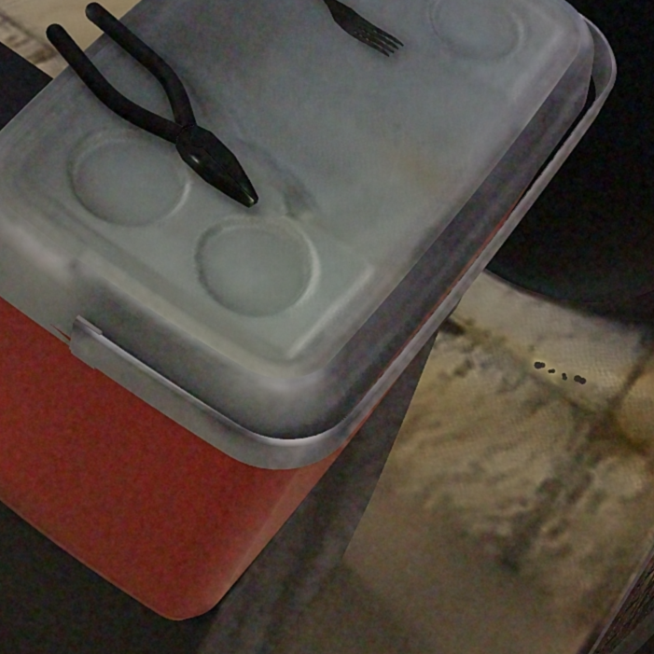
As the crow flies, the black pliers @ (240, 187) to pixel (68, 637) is 64 cm.
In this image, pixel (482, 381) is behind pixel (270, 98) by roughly 113 cm.
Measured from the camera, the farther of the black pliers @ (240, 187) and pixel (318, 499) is pixel (318, 499).
